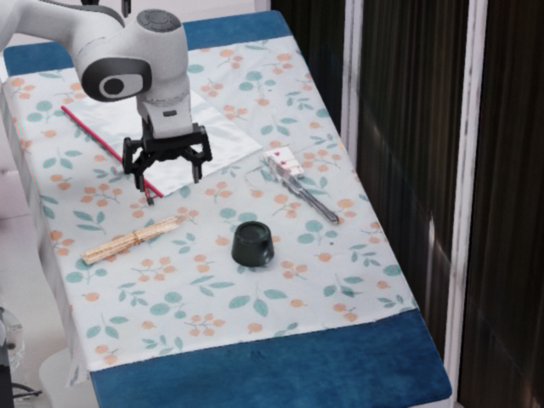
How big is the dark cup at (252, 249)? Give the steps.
Real size ≈ 8.5 cm
Opposite edges: (252, 221), (252, 267)
Size in the image = 267 − 221 = 46 px
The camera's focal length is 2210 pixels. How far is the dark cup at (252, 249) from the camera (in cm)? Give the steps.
Distance = focal length × real size ÷ size in the image = 2210 × 8.5 ÷ 46 = 408.4 cm
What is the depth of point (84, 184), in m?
4.107
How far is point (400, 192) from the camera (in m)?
4.614
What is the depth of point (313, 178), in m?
4.121
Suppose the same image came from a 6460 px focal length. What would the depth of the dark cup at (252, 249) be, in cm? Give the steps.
Distance = focal length × real size ÷ size in the image = 6460 × 8.5 ÷ 46 = 1193.7 cm
